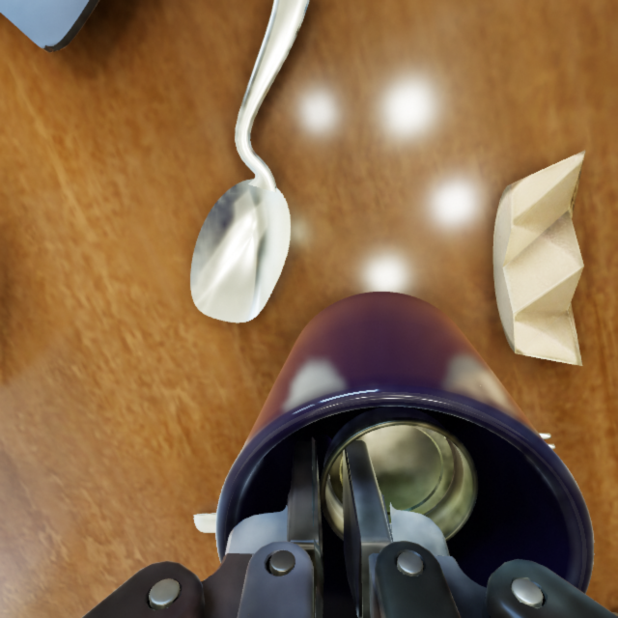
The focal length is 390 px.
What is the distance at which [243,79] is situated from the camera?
6.08 inches

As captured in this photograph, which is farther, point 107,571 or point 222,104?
point 107,571

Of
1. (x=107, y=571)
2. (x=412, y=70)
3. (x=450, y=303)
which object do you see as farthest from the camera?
(x=107, y=571)

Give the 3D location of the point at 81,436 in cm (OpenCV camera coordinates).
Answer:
(-12.1, 6.8, 21.0)

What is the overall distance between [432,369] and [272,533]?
0.049 metres

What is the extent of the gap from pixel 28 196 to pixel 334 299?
0.479 ft

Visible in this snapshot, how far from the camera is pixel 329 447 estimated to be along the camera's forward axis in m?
0.115

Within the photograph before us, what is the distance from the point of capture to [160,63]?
0.514ft

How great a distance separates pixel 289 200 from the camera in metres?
0.164

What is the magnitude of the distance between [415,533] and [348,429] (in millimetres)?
33

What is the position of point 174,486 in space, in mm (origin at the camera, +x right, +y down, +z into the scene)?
(-72, 95, 211)

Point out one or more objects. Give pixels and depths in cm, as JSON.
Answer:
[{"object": "metal spoon", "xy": [256, 245], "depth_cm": 16.9}, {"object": "tan zigzag strip", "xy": [556, 266], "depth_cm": 13.9}]

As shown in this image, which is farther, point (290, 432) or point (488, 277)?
point (488, 277)

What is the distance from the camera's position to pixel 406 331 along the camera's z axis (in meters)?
0.112

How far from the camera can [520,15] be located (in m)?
0.138

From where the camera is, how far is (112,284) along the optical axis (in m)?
0.185

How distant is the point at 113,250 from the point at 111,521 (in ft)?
0.508

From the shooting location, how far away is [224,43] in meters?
0.152
